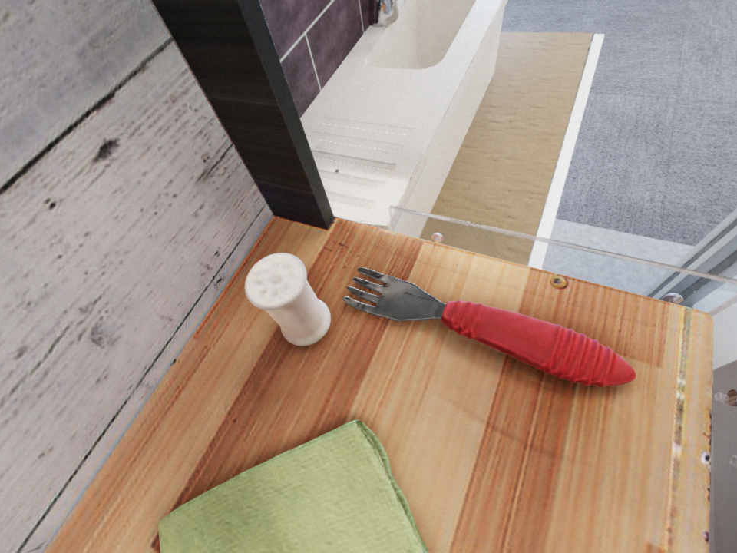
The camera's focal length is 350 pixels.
* **depth gap the spot at pixel (219, 191) vs the fork at (606, 370):** 0.037 m
* **depth reading for the white cylinder at (293, 300):** 0.154 m
* **3D dist the spot at pixel (58, 357) to the spot at pixel (47, 398):** 0.019 m
* **the spot at pixel (692, 51) depth:** 1.116 m
